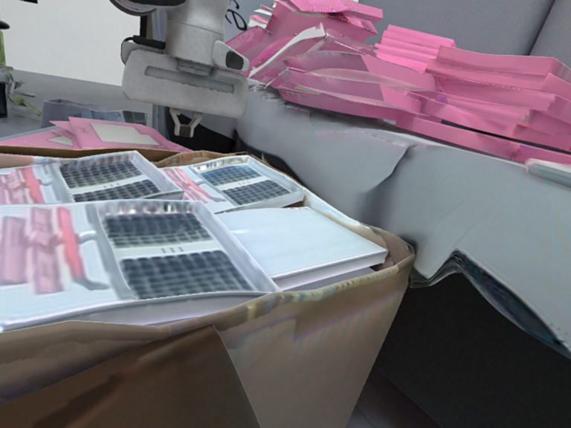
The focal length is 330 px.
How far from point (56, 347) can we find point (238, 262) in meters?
0.157

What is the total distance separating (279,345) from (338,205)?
0.262 meters

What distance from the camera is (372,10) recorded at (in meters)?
0.752

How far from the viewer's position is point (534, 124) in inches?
18.24

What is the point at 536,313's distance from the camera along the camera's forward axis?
276mm

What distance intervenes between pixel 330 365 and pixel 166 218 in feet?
0.715

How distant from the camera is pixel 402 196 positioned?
399mm

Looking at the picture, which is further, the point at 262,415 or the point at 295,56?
the point at 295,56

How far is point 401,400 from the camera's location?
2.026ft

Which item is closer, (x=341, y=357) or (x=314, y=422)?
(x=341, y=357)

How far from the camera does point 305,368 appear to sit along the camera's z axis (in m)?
0.293

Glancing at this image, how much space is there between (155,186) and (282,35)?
23.01 inches

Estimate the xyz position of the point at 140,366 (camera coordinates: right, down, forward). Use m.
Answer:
(-0.071, 0.074, 0.157)

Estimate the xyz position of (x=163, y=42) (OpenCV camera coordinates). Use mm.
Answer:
(-186, -259, 491)

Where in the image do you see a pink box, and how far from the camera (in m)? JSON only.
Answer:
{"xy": [458, 56], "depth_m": 0.517}

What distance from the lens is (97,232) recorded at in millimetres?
258

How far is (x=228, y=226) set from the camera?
35.1 cm

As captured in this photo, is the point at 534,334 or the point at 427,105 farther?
the point at 427,105
